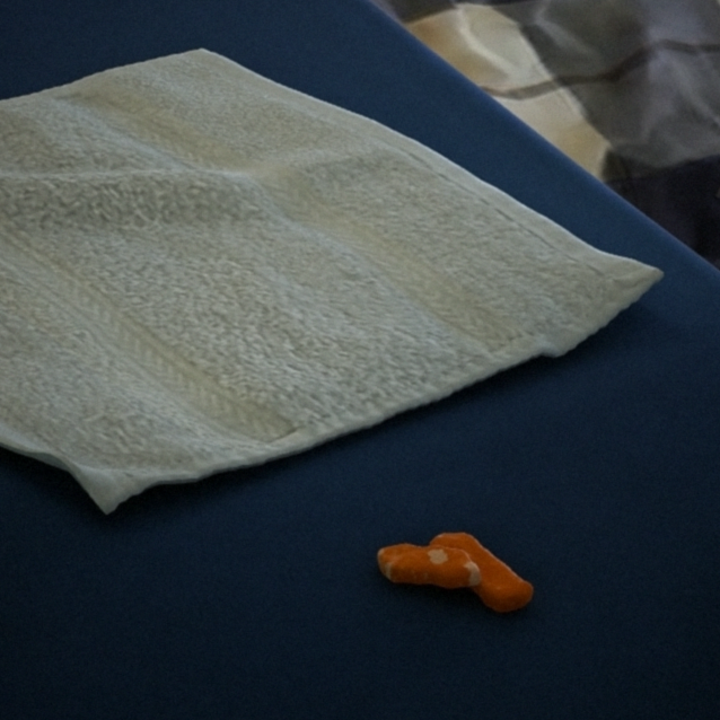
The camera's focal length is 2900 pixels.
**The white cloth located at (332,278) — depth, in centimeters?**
About 88.2 centimeters.

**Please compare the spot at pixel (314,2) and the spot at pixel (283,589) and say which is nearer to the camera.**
The spot at pixel (283,589) is nearer the lens.

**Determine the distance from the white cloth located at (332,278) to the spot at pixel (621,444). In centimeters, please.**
Around 11.3 centimeters, point to point.

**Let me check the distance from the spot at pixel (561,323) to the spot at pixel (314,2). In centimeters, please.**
I'd say 27.4 centimeters.

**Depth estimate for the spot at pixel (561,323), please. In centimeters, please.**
Somewhere near 86.7 centimeters.

